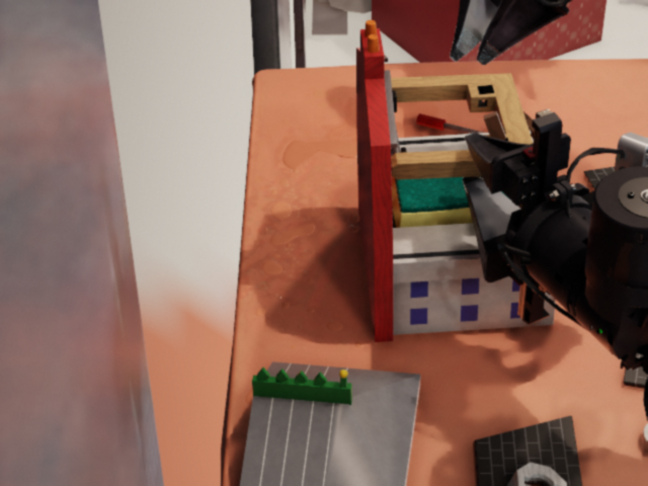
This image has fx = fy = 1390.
The rod at pixel (428, 122) and the house at pixel (419, 278) sit about 28.9 centimeters from each other.
For the house at pixel (419, 278) versus the rod at pixel (428, 122), the deeper object is the rod.
The z-distance from the camera to the spot at pixel (469, 341) is 105.2 centimeters.
Looking at the spot at pixel (599, 370) and the spot at pixel (134, 363), the camera sits closer to the spot at pixel (134, 363).
The actual distance between the spot at pixel (512, 153) and the spot at pixel (599, 370) is close to 21.1 centimeters.
Between the spot at pixel (480, 33) and the spot at pixel (512, 153), the one more in the foreground is the spot at pixel (512, 153).
The depth at the spot at pixel (347, 141) is 126.5 centimeters.
In this image, the depth of the spot at pixel (461, 359) is roughly 103.7 centimeters.
